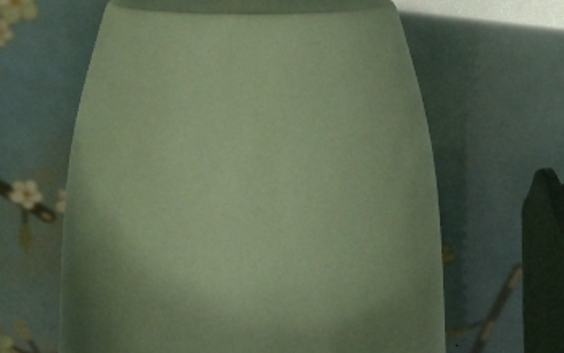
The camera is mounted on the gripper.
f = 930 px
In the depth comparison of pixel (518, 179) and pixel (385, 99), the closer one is pixel (385, 99).
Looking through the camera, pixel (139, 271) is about 14.2 cm away.
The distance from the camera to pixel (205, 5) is 15.8 cm.
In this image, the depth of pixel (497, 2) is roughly 18.9 cm.
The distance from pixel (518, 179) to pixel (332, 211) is 7.8 cm.
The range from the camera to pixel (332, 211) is 13.9 cm.
